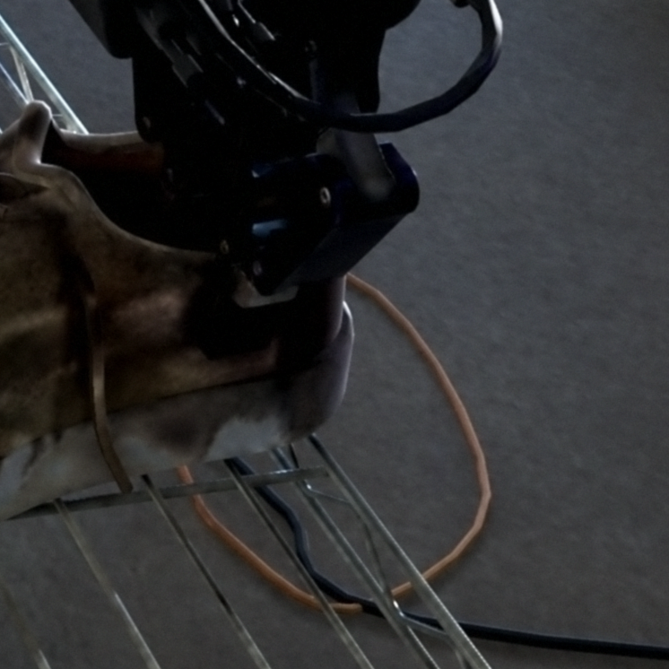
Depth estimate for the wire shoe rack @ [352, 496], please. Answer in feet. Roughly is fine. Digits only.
3

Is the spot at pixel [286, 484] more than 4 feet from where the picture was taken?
yes

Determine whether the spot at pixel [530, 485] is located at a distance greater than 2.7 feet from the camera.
yes

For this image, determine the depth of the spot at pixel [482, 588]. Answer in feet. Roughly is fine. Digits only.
6

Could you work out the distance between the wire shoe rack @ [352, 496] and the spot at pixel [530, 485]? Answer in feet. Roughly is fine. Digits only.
4

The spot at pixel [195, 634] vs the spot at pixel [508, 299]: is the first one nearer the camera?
yes

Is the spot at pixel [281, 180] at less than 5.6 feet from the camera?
yes

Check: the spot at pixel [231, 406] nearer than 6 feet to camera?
yes

